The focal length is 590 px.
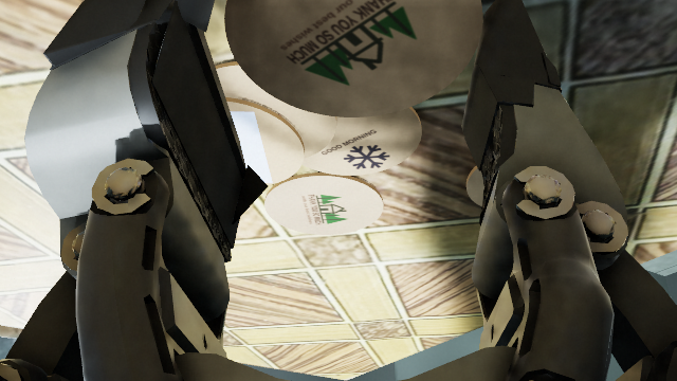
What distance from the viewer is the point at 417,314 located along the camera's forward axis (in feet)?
1.30

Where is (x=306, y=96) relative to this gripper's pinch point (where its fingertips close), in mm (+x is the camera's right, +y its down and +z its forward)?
(-11, 13, 14)

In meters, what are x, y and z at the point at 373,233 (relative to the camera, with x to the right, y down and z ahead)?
(0.018, 0.021, 0.296)

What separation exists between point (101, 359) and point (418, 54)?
0.09m

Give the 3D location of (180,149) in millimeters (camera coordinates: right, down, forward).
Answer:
(-26, -7, 99)

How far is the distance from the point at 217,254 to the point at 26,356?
0.121 ft

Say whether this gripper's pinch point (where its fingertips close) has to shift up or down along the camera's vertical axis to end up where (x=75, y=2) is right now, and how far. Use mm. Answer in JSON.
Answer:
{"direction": "up", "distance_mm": 19}

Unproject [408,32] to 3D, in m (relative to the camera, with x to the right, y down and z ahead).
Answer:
(0.015, -0.033, 0.124)

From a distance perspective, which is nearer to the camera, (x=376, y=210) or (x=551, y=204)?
(x=551, y=204)

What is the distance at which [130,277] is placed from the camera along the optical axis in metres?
0.07

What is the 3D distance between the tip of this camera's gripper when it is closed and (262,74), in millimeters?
24

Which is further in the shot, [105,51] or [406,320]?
[406,320]

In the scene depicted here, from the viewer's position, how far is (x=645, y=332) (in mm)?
86

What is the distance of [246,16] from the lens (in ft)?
0.40

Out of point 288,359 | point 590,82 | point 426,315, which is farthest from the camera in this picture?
point 288,359

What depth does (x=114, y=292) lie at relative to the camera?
0.233 feet

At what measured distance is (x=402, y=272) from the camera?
0.34 metres

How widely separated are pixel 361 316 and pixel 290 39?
300 millimetres

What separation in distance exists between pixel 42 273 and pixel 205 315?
27.2 cm

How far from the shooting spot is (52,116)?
0.274 feet

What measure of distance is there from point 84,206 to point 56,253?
9.93 inches

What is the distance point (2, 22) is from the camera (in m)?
0.18

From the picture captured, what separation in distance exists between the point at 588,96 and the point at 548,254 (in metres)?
0.15

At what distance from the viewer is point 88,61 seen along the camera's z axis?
86 mm

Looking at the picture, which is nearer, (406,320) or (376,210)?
(376,210)

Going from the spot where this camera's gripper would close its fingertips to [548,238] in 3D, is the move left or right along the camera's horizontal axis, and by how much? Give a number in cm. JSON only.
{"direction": "right", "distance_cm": 2.5}

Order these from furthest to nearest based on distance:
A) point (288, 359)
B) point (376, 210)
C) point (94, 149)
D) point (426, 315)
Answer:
point (288, 359), point (426, 315), point (376, 210), point (94, 149)
